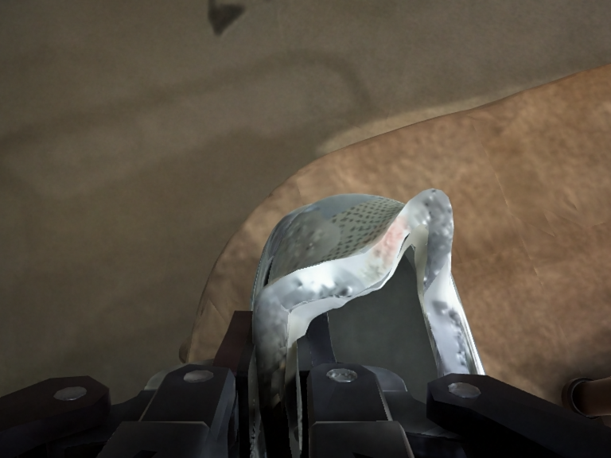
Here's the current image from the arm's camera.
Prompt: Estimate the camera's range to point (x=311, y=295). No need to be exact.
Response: 11 cm

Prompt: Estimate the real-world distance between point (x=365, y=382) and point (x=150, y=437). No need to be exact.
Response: 4 cm

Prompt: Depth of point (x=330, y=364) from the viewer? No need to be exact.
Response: 10 cm

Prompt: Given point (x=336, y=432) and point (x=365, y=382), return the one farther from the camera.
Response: Point (x=365, y=382)

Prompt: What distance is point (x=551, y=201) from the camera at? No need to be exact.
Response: 29 cm

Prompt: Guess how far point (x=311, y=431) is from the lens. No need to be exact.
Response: 7 cm

